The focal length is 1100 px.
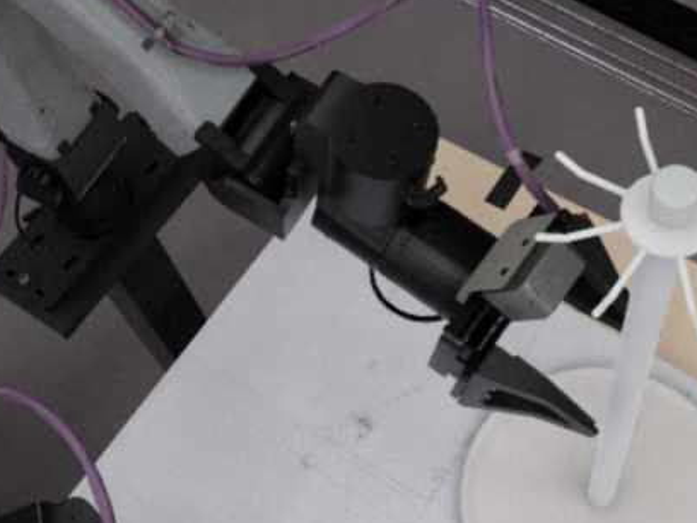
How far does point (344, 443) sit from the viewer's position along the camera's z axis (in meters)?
0.874

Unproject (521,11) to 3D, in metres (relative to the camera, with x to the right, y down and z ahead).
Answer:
(0.304, -0.438, 1.922)

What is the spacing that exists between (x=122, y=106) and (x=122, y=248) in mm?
1060

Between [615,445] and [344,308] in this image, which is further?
[344,308]

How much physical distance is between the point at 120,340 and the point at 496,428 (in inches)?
39.99

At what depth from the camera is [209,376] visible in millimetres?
919

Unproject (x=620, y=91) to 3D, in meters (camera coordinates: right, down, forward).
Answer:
(0.457, -0.285, 1.831)

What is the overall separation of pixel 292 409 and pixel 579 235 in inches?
18.53

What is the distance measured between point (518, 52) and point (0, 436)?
106.3 centimetres

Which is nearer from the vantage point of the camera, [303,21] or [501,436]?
[501,436]

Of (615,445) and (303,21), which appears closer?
(615,445)

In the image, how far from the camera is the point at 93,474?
1.917 ft

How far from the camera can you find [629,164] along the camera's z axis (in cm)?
175.8

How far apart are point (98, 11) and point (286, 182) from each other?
140mm

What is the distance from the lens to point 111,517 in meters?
0.582

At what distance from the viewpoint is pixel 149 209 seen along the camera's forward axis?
995 mm

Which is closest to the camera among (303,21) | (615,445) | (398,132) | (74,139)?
(398,132)

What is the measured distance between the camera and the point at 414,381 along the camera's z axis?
89.1 centimetres

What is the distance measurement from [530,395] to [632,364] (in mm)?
58

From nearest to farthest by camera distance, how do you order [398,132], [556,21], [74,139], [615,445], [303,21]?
[398,132]
[615,445]
[74,139]
[556,21]
[303,21]

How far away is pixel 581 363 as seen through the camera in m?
0.878

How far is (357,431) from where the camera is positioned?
87.7 cm

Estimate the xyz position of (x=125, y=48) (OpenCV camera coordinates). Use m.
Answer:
(-0.121, -0.116, 0.605)
